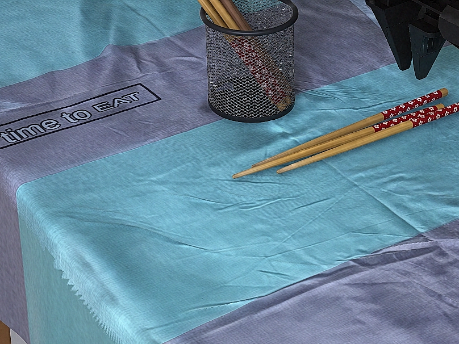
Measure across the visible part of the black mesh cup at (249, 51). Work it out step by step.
Physical size ≈ 12.1 cm
Endpoints: (249, 2), (249, 122)
Size in pixels = 122 - 2 = 120 px
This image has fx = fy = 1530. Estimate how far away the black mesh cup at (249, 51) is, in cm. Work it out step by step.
Distance = focal length · physical size / size in pixels = 1530 · 12.1 / 120 = 154.3 cm
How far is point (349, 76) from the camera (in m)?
1.54
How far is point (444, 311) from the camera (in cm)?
121.0
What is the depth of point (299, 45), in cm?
159.8
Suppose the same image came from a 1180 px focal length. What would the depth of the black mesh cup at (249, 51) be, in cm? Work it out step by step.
Distance = focal length · physical size / size in pixels = 1180 · 12.1 / 120 = 119.0 cm
